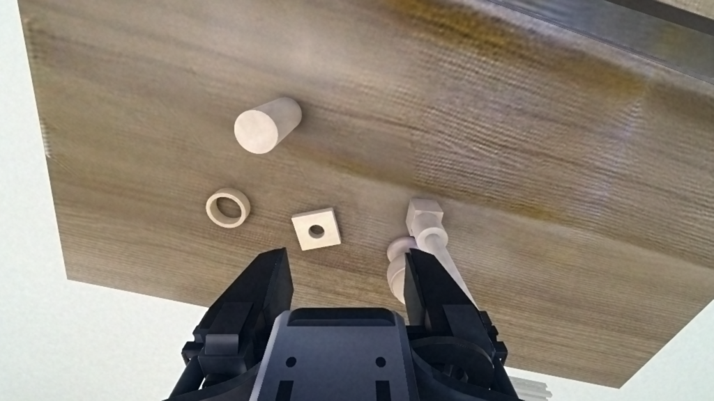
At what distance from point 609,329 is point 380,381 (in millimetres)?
508

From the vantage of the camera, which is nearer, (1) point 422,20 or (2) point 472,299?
(2) point 472,299

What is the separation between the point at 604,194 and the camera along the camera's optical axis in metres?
0.307

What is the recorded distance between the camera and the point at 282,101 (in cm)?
23.9

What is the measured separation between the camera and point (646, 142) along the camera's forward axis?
0.284 meters

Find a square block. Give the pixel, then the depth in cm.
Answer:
(332, 230), 31.5 cm

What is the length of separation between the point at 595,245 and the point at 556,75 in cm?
20.8

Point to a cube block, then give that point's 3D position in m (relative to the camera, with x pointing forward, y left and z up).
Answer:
(433, 207), at (0.290, -0.078, -0.007)

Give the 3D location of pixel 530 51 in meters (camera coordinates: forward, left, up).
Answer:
(0.250, -0.152, 0.131)

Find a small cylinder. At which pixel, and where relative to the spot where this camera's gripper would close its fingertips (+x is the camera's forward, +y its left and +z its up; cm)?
(420, 229), offset (13.0, -6.2, 0.4)

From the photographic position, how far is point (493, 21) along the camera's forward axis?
0.241 m

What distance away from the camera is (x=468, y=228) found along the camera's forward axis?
1.066 ft

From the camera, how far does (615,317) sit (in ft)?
1.253

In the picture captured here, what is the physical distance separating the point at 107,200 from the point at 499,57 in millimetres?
420

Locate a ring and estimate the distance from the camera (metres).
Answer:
[222, 221], 0.307 metres

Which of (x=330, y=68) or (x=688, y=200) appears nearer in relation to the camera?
(x=330, y=68)

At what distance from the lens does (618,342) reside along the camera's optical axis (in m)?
0.403

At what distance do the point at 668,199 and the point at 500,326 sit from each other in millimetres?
237

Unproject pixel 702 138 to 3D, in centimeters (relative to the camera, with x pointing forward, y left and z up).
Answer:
(28.2, -34.1, 6.2)

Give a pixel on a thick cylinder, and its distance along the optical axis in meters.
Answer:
(265, 124), 0.188 meters

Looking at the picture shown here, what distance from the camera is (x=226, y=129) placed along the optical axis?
27.8 cm

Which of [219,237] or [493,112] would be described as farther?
[219,237]
